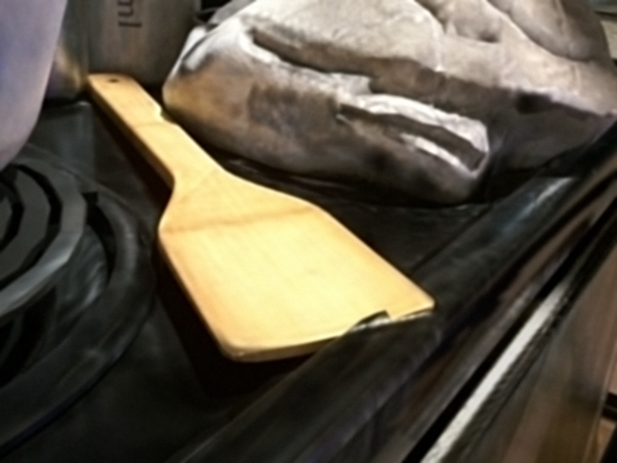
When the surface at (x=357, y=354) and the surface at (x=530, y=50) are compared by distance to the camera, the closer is the surface at (x=357, y=354).
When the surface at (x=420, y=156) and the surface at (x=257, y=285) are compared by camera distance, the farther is the surface at (x=420, y=156).
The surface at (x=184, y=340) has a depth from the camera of 19.9 centimeters.
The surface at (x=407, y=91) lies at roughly 29.4 centimeters from the camera.
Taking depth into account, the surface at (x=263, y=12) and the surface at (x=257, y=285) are 16.0 centimeters apart.
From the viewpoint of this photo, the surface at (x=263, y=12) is 32.1 centimeters away.
